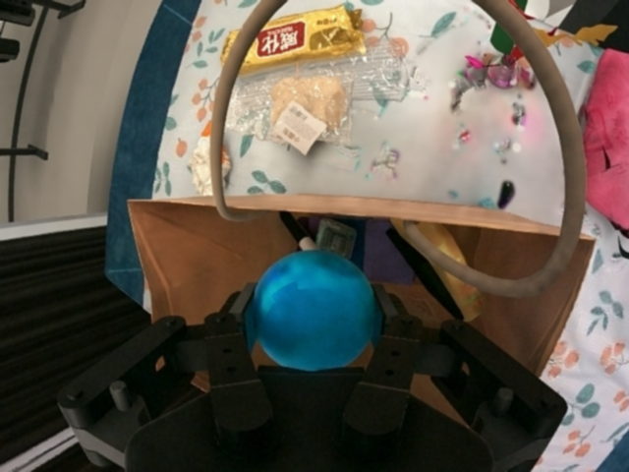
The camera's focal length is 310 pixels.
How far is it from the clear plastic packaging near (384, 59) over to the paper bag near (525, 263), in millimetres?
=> Roughly 255 millimetres.
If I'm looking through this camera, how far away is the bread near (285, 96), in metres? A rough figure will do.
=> Roughly 0.32 metres.
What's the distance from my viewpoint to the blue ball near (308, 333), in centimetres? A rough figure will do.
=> Roughly 11 centimetres.
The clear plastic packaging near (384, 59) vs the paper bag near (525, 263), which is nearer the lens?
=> The paper bag.
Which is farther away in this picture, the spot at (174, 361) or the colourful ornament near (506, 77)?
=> The colourful ornament near (506, 77).
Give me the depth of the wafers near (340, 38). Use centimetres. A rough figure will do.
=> Roughly 29 centimetres.
